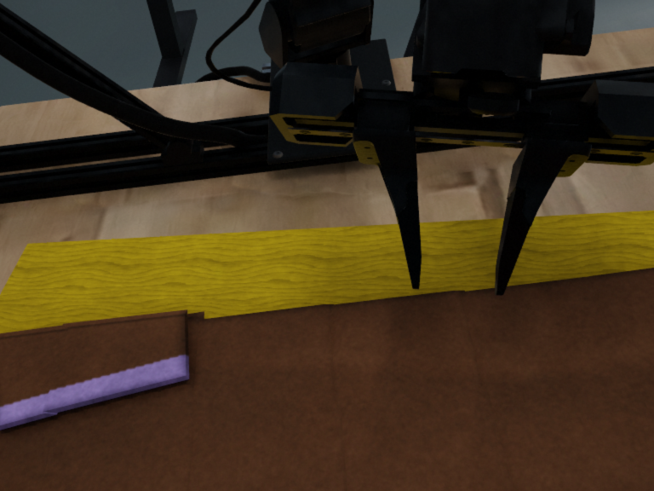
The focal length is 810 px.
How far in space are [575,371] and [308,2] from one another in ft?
1.23

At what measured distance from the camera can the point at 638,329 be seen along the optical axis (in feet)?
1.36

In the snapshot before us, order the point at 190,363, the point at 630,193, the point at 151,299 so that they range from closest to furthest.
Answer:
the point at 190,363
the point at 151,299
the point at 630,193

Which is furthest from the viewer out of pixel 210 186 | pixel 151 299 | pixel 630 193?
pixel 210 186

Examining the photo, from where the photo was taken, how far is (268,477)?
14.72 inches

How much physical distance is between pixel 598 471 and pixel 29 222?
565 millimetres

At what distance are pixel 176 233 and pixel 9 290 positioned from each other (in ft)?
0.69

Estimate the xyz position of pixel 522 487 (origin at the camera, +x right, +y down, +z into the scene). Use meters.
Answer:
(0.086, 0.106, 0.353)

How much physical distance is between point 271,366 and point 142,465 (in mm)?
81

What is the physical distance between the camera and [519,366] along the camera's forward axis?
1.327 feet

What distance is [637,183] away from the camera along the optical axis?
68.0 cm

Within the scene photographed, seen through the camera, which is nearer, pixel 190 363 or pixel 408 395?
pixel 408 395

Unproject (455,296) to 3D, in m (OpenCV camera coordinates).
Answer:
(0.071, 0.028, 0.449)

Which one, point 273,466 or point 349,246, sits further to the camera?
point 349,246

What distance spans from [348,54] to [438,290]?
32.3 cm

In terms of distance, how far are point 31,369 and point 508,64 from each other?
0.969ft

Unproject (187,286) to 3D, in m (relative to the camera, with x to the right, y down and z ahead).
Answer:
(-0.084, 0.025, 0.490)

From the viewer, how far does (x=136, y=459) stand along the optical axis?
392mm

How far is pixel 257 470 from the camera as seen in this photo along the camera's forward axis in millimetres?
377

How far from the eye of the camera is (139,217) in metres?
0.73

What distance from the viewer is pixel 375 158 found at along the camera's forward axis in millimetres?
408

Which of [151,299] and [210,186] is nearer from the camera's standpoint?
[151,299]

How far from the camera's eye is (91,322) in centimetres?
46.6
